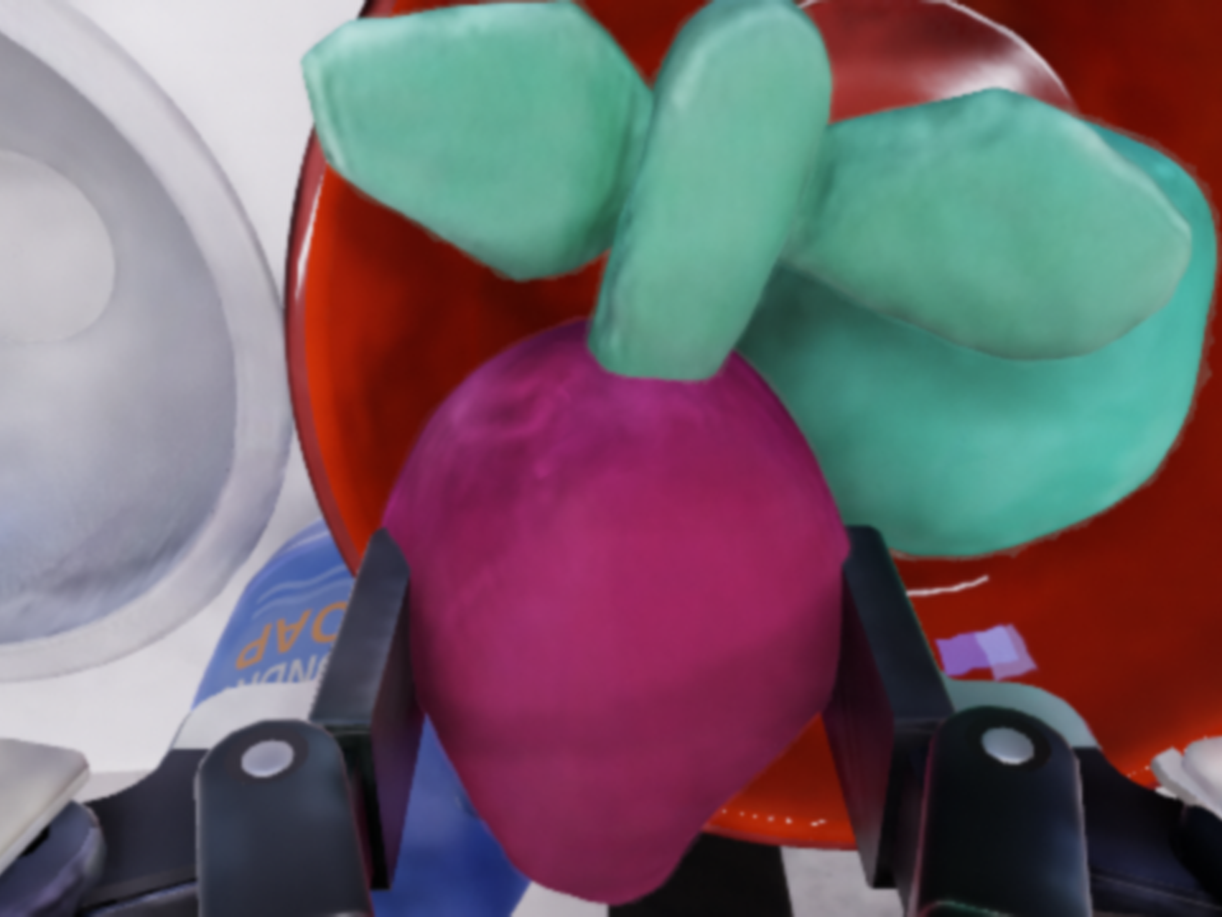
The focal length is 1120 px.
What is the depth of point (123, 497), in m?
0.277
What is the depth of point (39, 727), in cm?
26.6
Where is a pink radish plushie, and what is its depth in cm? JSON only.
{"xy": [681, 533], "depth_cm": 11.2}
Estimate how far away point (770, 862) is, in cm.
50.6
